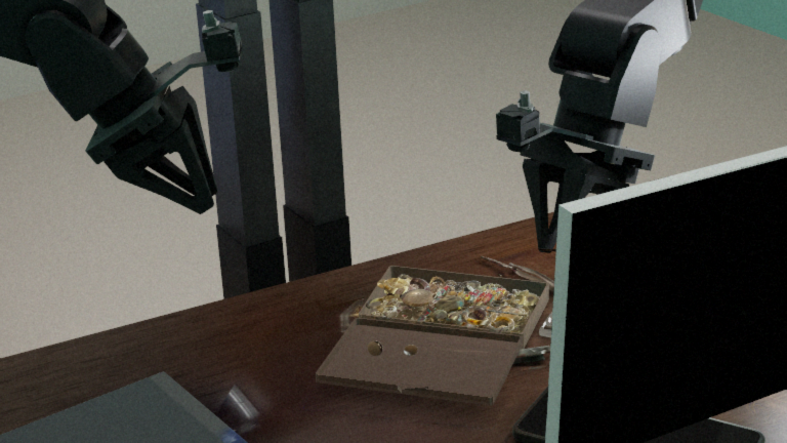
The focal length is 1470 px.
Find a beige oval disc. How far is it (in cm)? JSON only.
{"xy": [419, 300], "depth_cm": 122.8}
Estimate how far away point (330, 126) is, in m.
1.771
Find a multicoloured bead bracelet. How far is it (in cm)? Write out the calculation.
Position in the image: (497, 294)
Opposite edges: (464, 297), (509, 292)
Size in the image = √((509 − 464)² + (297 − 292)²) = 45 px
True size ≈ 3.8 cm
Distance = focal length × true size ÷ size in the image = 1470 × 3.8 ÷ 45 = 124.1 cm
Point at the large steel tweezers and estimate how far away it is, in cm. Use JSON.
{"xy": [533, 278], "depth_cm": 130.3}
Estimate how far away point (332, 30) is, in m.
1.723
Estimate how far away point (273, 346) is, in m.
1.223
